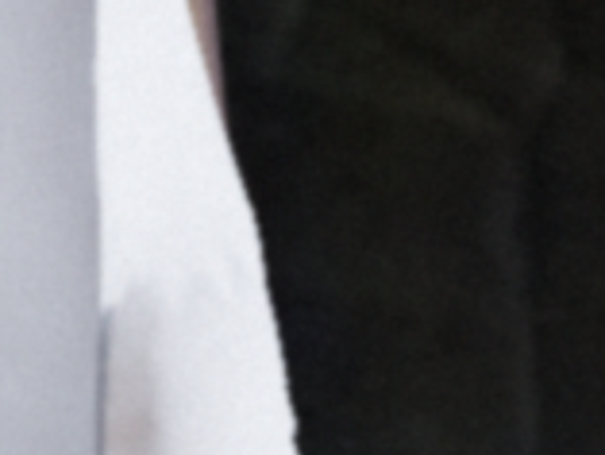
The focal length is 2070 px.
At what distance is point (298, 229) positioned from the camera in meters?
0.719

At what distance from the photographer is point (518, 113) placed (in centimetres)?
66.6

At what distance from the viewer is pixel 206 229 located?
99mm

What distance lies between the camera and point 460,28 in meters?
0.646

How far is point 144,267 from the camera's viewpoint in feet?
0.319

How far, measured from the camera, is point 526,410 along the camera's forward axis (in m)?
0.752

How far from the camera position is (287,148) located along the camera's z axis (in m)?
0.696

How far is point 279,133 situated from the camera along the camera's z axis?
692 millimetres

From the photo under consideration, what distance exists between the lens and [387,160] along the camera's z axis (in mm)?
690
